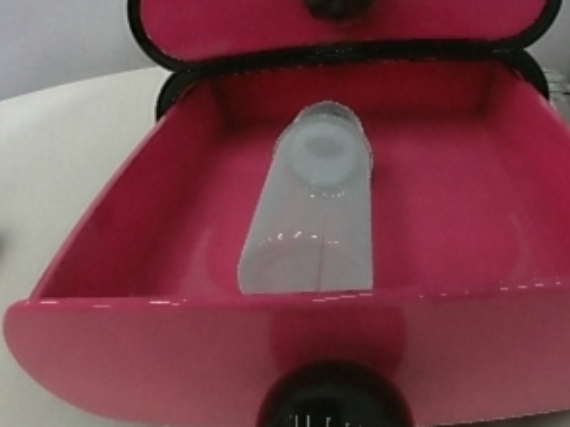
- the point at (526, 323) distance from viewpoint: 67 mm.
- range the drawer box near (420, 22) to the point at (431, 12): 7 mm.
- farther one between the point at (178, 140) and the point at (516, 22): The point at (178, 140).
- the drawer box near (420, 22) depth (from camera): 165 mm.
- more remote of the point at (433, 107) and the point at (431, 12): The point at (433, 107).
